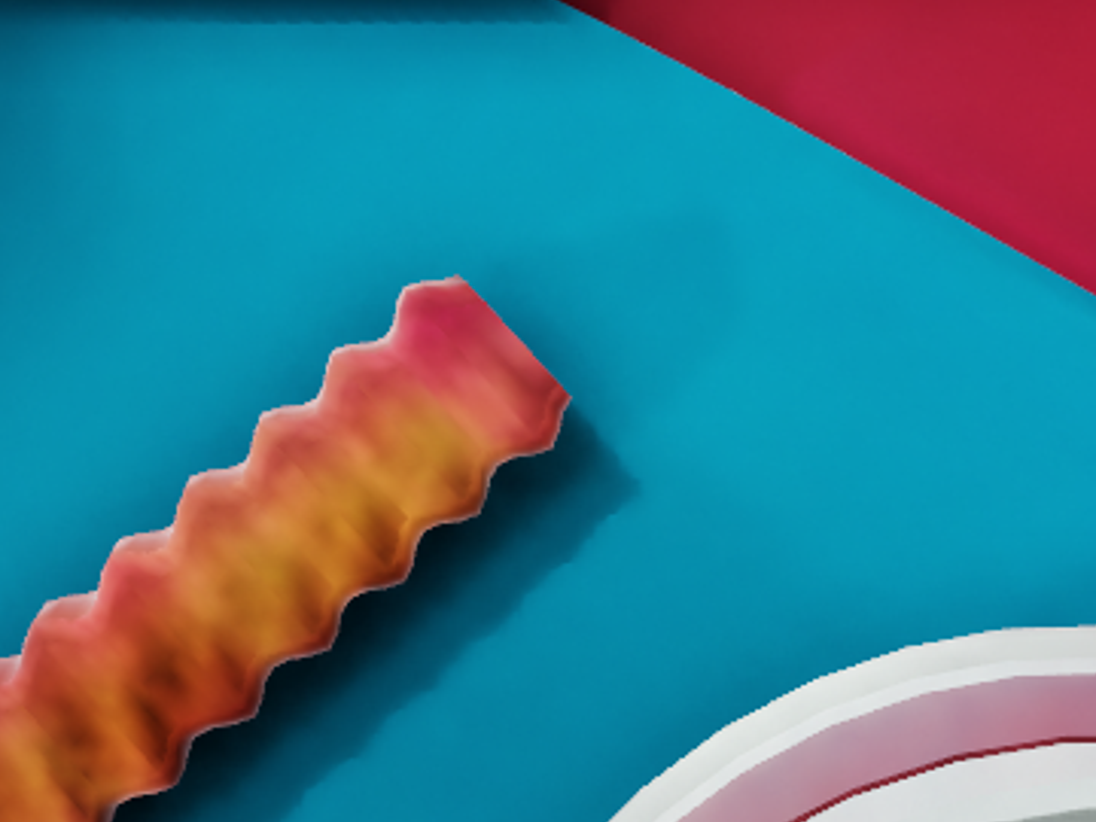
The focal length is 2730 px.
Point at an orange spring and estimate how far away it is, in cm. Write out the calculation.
Position in the image: (98, 713)
Opposite edges: (103, 566), (236, 722)
Span in pixels = √((236 - 103)² + (722 - 566)²) = 205 px
Real span ≈ 1.4 cm
Depth = focal length · real span / span in pixels = 2730 · 1.4 / 205 = 18.6 cm
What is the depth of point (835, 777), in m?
0.117
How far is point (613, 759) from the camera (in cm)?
19.2
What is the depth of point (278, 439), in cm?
18.6
